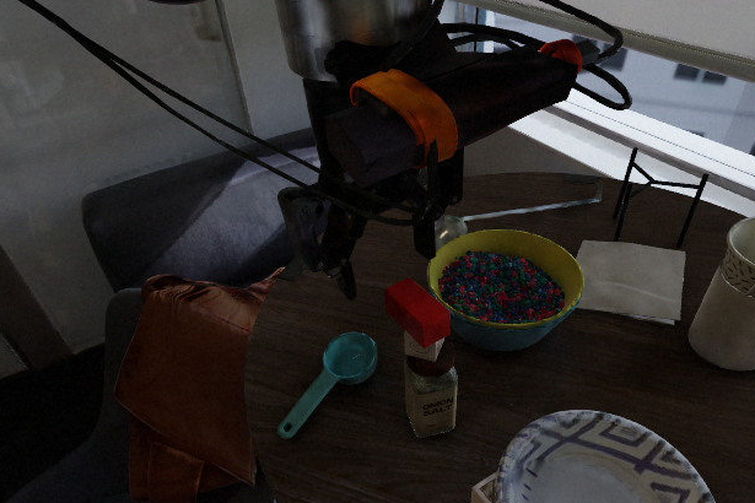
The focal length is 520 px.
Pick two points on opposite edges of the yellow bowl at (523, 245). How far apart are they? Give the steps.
Real size ≈ 17.5 cm
Edges: (427, 279), (584, 279)
Size in the image = 584 − 427 = 157 px
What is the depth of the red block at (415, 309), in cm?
45.7
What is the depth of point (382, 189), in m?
0.368
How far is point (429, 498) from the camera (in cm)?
49.0
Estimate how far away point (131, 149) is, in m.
1.804
